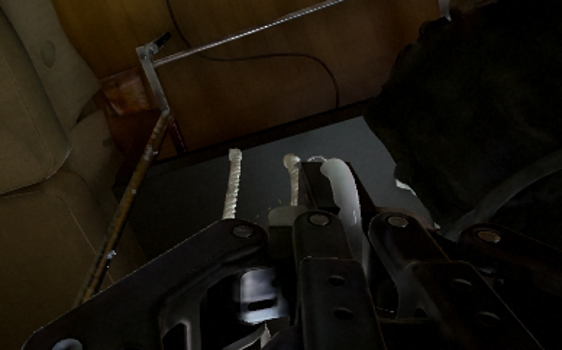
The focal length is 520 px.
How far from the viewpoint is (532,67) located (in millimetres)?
598

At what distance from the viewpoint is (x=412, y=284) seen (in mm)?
105

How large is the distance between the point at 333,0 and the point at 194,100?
0.465 m

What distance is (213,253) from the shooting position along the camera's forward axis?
0.360 feet

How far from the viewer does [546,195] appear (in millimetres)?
498

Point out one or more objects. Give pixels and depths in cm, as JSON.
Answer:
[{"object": "clothes rack", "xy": [142, 168], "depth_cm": 100.8}, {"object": "orange-brown packet", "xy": [126, 97], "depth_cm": 137.6}]

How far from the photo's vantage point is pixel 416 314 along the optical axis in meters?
0.104

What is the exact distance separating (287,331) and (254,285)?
0.025m

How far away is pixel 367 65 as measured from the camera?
1.396 meters

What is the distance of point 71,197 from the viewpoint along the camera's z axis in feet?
3.520

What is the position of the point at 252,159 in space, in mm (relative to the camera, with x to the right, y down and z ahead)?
(-59, -32, 1008)

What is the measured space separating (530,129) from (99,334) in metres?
0.546

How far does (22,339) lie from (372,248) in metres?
1.314

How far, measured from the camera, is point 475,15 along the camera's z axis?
0.740 m

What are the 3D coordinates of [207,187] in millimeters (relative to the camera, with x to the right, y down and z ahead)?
(-150, 23, 1033)
